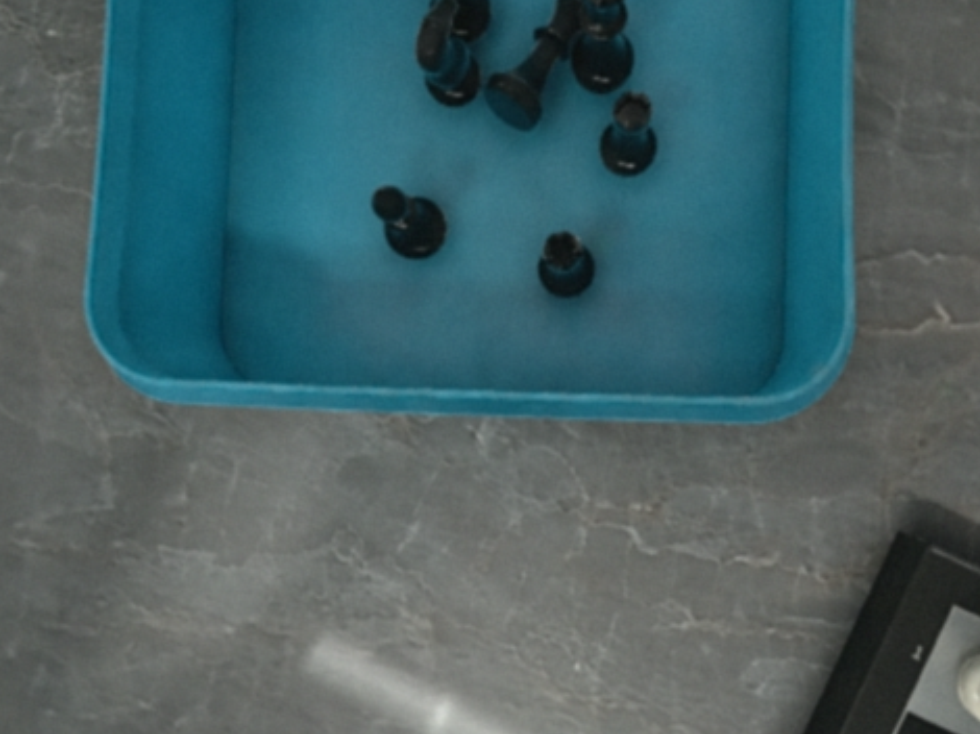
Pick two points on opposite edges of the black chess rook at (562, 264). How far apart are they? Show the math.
Real span ≈ 1.7 cm
Edges: (538, 264), (593, 264)
Apparent span = 593 − 538 = 55 px
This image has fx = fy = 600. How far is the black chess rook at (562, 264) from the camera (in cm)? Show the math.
Depth = focal length × real span ÷ apparent span = 600 × 1.7 ÷ 55 = 18.5 cm
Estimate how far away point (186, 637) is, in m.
0.200
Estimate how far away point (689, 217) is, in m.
0.189
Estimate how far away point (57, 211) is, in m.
0.207
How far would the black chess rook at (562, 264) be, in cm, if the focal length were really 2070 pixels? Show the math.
Depth = focal length × real span ÷ apparent span = 2070 × 1.7 ÷ 55 = 64.0 cm
